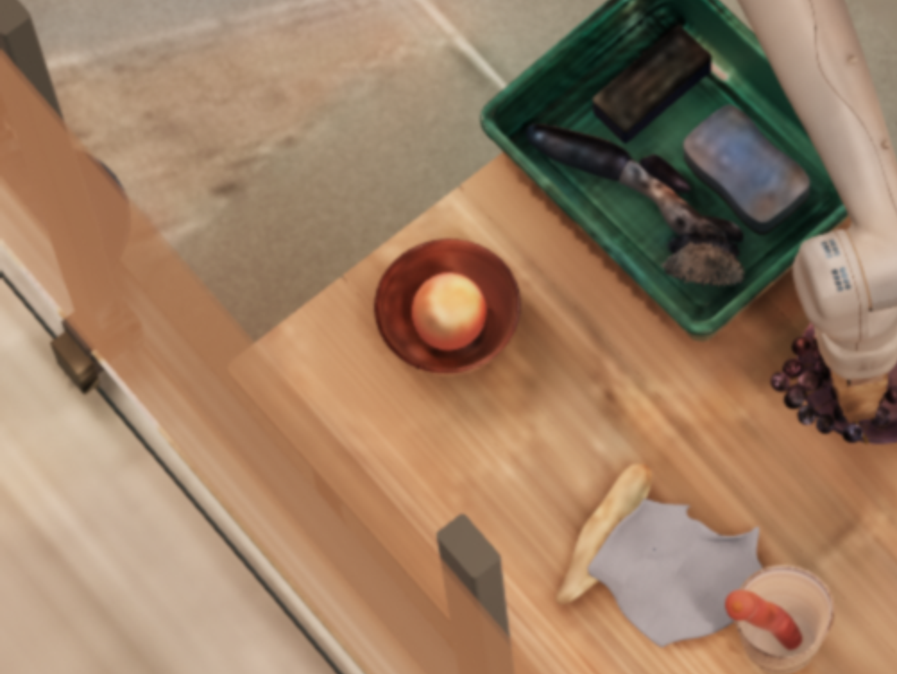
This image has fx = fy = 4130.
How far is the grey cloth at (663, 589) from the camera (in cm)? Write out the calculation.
Real size ≈ 12.1 cm
Edge pixels: (637, 629), (705, 527)
Size in pixels = √((705 − 637)² + (629 − 527)²) = 123 px
Depth = focal length × real size / size in pixels = 4130 × 12.1 / 123 = 406.3 cm
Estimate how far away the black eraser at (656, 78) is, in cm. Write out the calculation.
Real size ≈ 12.6 cm
Edge pixels: (605, 123), (699, 43)
Size in pixels = √((699 − 605)² + (123 − 43)²) = 123 px
Depth = focal length × real size / size in pixels = 4130 × 12.6 / 123 = 423.1 cm
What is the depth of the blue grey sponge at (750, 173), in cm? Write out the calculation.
Real size ≈ 12.9 cm
Edge pixels: (701, 123), (791, 214)
Size in pixels = √((791 − 701)² + (214 − 123)²) = 128 px
Depth = focal length × real size / size in pixels = 4130 × 12.9 / 128 = 416.2 cm
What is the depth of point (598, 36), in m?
4.149
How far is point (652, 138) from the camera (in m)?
4.158
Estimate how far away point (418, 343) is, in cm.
408.0
